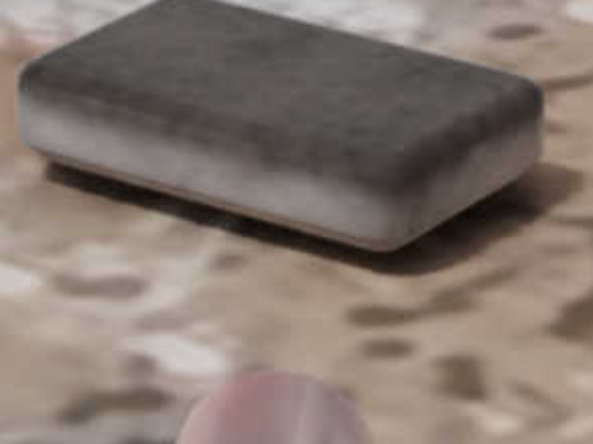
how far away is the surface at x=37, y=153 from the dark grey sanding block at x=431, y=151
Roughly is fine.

0.05m

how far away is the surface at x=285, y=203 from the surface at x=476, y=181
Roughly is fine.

0.02m

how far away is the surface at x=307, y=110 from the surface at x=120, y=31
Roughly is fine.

0.03m

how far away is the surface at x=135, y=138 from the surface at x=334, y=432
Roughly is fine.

0.16m

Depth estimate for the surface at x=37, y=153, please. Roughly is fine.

0.50m

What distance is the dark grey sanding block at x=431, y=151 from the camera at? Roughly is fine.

0.48m

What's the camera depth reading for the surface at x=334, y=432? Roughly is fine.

0.33m

